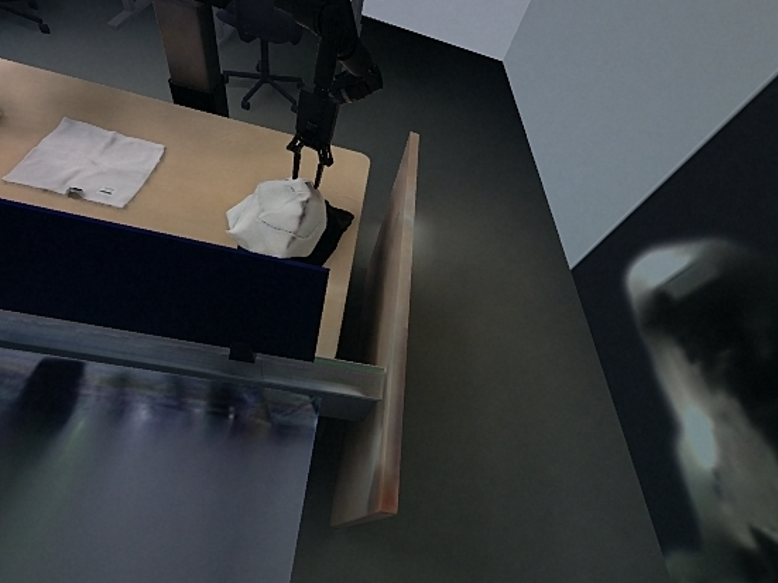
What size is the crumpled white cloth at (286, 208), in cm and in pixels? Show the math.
Physical span: about 17.2 cm
Edges: (259, 208), (323, 208)
Span in the image = 323 - 259 = 64 px
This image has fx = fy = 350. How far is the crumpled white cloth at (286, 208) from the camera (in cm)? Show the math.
Depth = focal length * physical span / span in the image = 350 * 17.2 / 64 = 94.1 cm
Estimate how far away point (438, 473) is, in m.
1.541
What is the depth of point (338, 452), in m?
1.488
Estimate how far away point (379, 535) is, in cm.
136.5
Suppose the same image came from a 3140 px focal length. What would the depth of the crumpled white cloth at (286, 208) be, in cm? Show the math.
Depth = focal length * physical span / span in the image = 3140 * 17.2 / 64 = 843.9 cm
